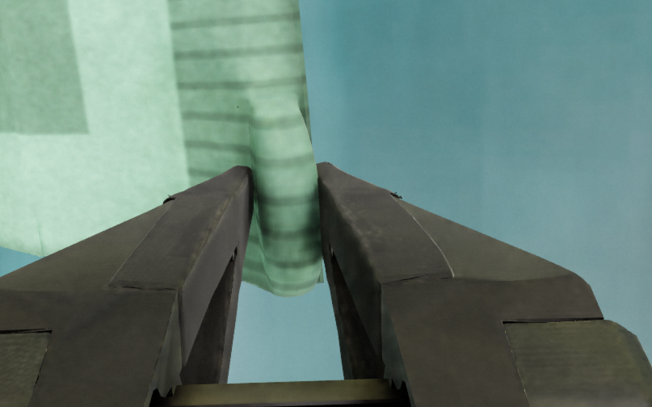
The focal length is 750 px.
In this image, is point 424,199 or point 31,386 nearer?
point 31,386

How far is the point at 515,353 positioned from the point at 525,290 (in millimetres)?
10

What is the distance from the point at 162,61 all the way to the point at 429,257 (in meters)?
0.105

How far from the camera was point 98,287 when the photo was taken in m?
0.089

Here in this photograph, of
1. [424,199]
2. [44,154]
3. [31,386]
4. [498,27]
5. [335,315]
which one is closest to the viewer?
[31,386]

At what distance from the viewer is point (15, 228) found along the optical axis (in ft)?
0.702

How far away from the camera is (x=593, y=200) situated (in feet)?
1.624

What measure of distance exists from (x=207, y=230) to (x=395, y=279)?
34 millimetres

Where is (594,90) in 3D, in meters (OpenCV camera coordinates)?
(0.172, -0.073, 0.480)

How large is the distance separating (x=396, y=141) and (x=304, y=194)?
1.306ft

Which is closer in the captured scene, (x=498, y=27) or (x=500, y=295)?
(x=500, y=295)

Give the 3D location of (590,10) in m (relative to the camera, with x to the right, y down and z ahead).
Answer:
(0.166, -0.122, 0.471)

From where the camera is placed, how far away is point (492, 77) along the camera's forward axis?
504 mm

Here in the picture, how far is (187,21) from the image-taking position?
17.3cm

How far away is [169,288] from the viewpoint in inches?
3.49

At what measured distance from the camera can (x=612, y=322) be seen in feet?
0.276

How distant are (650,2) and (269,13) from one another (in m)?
0.369

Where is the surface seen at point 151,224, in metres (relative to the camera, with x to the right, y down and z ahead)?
(-0.027, 0.003, 0.116)

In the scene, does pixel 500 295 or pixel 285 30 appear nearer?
pixel 500 295

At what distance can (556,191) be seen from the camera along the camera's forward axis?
503mm

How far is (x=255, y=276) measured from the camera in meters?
0.174

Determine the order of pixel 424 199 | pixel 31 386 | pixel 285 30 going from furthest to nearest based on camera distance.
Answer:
pixel 424 199 → pixel 285 30 → pixel 31 386

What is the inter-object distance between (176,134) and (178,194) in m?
0.051
